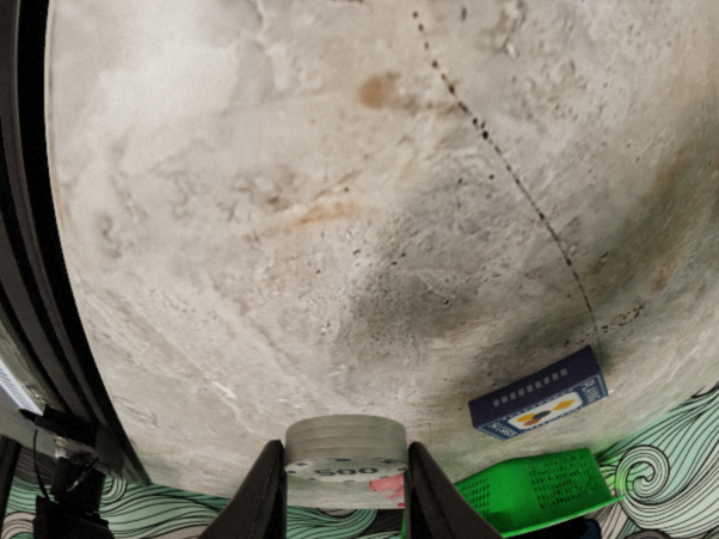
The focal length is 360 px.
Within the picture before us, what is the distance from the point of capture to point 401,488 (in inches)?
12.48

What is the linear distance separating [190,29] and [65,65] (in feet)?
0.14

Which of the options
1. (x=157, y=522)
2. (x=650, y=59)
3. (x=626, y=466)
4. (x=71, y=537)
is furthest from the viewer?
(x=157, y=522)

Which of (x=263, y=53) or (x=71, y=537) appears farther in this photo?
(x=71, y=537)

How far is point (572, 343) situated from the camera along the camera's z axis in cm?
18.2

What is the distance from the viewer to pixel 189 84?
0.256 feet

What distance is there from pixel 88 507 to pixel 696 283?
55.7 cm

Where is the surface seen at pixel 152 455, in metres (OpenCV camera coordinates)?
(-0.238, 0.216, 0.325)

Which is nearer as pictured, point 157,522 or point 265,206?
point 265,206

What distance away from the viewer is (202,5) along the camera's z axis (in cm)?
6.4

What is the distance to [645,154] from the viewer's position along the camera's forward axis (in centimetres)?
9.7

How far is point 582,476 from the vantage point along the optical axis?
36.0cm

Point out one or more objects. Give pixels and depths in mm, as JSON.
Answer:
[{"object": "green plastic basket", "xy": [504, 504], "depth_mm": 327}, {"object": "blue card deck box", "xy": [492, 414], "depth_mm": 206}]

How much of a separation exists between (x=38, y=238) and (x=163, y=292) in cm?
6.2

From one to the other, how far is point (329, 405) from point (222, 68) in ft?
0.64

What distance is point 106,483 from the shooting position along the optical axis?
47.5 centimetres

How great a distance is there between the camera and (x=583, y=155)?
9.9 centimetres

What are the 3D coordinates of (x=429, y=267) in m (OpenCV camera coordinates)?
(0.026, -0.001, 0.132)
